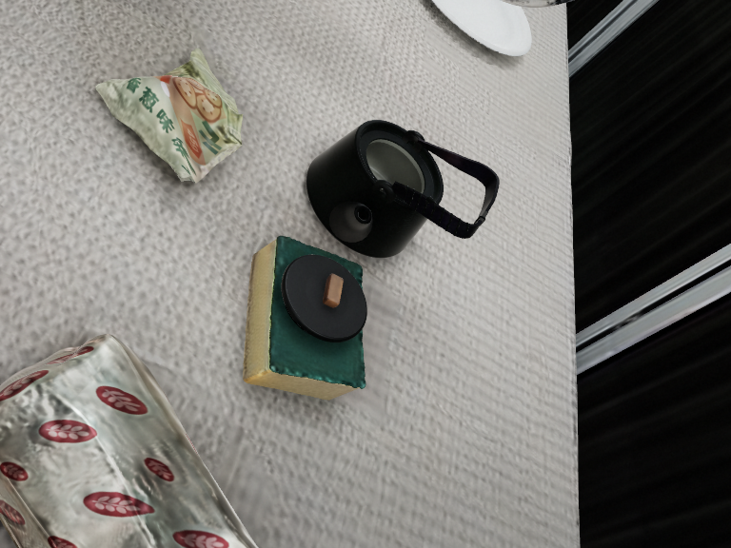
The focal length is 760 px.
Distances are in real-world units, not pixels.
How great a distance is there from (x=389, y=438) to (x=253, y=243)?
0.504 ft

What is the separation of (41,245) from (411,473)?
256 millimetres

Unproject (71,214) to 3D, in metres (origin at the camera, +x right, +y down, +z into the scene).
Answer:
(-0.165, -0.033, 0.428)

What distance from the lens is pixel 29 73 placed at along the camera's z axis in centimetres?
46.0

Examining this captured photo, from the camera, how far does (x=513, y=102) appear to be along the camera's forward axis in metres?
0.817

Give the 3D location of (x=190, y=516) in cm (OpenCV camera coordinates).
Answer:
(-7.9, 10.9, 34.2)

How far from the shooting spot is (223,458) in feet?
1.334

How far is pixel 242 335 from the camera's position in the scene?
0.455 meters

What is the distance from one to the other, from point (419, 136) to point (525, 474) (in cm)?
25.5

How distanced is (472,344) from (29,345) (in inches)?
12.46

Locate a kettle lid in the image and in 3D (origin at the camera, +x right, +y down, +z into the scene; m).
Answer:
[329,295], at (-0.021, 0.013, 0.452)

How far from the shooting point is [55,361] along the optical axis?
353mm

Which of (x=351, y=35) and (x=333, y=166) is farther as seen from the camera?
(x=351, y=35)

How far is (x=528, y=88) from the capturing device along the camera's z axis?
2.807 ft

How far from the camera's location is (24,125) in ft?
1.442

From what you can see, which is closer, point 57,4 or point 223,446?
point 223,446

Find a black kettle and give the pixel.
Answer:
[380,176]

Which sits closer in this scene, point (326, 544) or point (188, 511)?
point (188, 511)

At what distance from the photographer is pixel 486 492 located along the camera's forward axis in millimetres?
505
